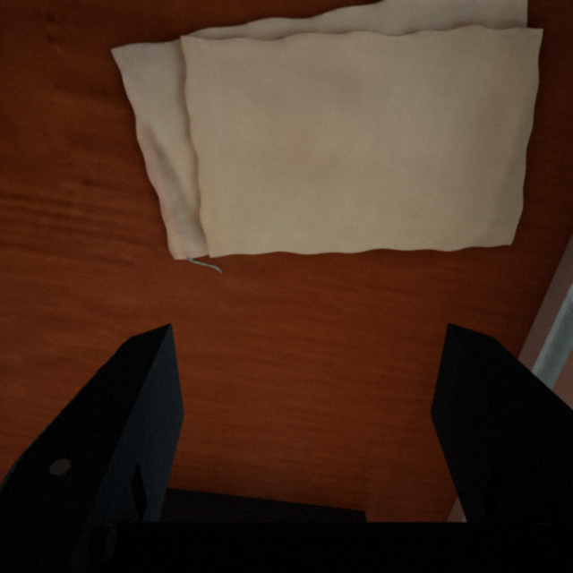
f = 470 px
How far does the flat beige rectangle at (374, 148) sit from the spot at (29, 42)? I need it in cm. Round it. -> 11
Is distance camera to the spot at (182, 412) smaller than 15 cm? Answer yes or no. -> yes
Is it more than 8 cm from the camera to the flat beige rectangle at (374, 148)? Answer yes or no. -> yes
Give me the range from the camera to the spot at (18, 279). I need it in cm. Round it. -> 18
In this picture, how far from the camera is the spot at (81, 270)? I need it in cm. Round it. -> 17
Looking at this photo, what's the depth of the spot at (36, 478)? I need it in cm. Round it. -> 6
